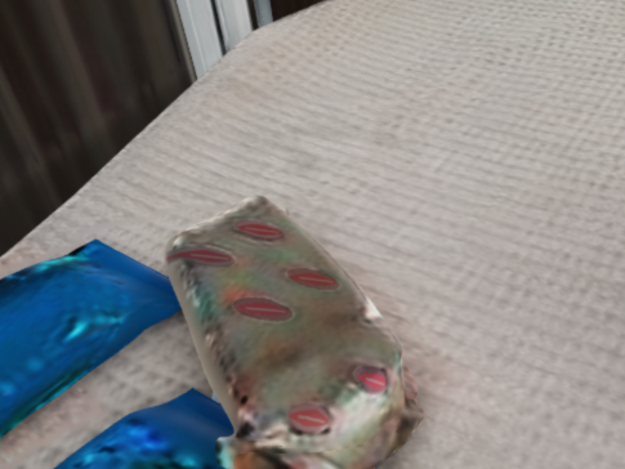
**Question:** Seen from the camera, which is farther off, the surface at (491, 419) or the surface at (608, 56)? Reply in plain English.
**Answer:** The surface at (608, 56) is the farther one.

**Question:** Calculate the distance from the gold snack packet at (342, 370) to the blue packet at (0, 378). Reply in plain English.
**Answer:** Roughly 15.0 cm.

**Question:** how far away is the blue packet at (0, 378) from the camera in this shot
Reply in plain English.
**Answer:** 29.7 cm or so.

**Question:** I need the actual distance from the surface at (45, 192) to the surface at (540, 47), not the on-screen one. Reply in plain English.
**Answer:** Roughly 42.1 cm.

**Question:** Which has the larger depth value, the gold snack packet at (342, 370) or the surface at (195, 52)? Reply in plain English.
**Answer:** Farther: the surface at (195, 52)

